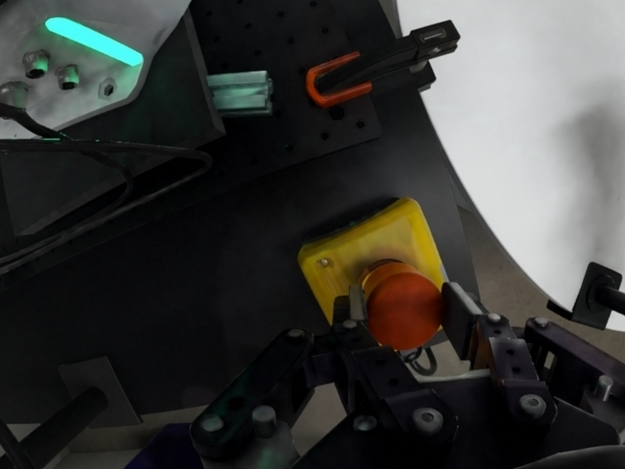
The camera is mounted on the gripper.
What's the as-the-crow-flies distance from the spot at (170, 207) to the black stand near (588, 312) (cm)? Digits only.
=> 51.6
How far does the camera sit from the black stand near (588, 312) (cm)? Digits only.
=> 37.2
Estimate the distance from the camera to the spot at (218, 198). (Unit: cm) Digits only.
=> 25.2
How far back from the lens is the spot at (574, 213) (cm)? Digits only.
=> 36.9
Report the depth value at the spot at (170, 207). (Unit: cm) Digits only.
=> 24.3
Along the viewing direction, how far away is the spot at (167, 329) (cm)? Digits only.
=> 26.6
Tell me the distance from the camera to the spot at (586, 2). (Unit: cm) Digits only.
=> 33.6
